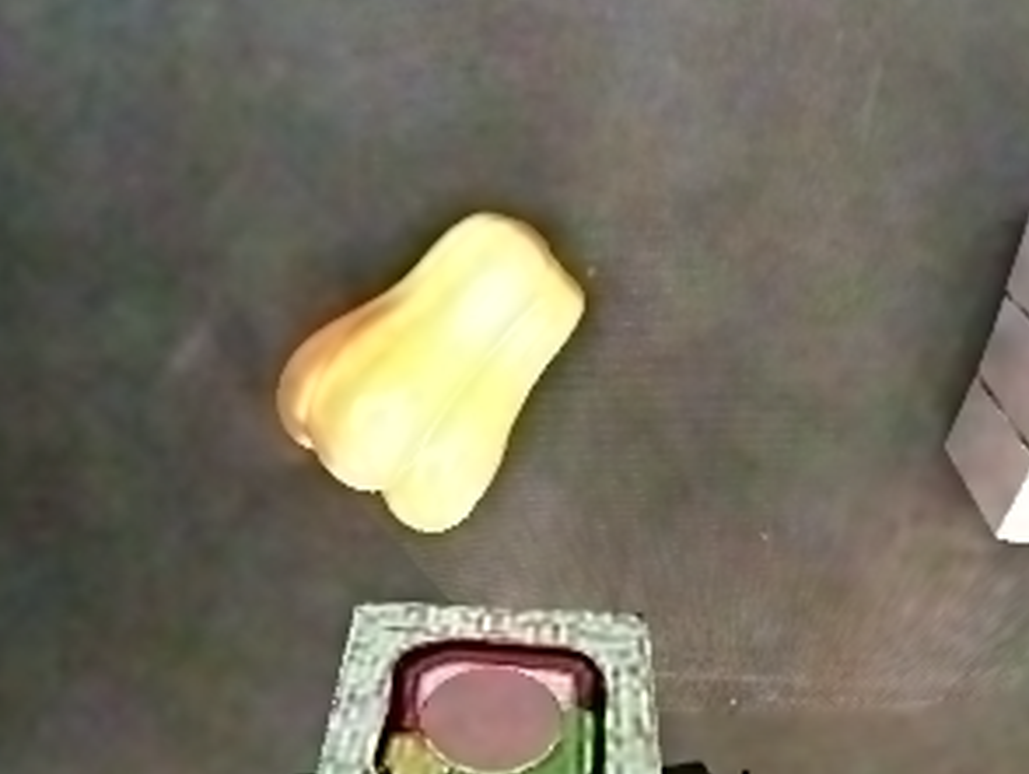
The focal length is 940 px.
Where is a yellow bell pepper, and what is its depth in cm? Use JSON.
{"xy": [491, 330], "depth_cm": 16.9}
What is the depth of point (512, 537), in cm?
23.9
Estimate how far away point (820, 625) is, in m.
0.256
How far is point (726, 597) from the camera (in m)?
0.250
